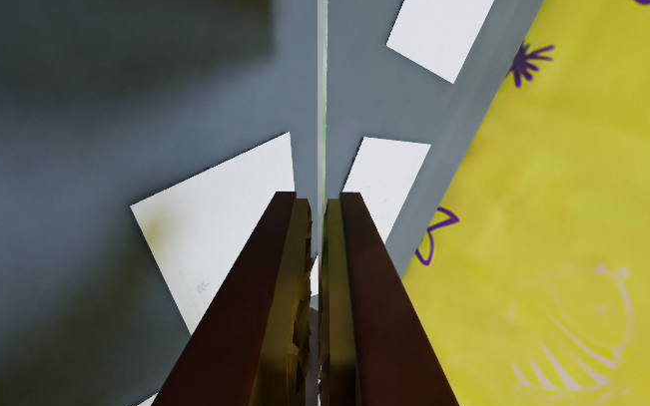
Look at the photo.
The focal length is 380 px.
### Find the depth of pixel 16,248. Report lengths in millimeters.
143 mm

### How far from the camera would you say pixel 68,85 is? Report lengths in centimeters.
13.3 cm

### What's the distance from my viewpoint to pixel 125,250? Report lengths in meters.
0.178 m

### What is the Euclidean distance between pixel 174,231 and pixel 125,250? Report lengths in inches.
1.0 in

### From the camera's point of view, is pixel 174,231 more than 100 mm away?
yep

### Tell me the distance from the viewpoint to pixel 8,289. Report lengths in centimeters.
14.8 cm

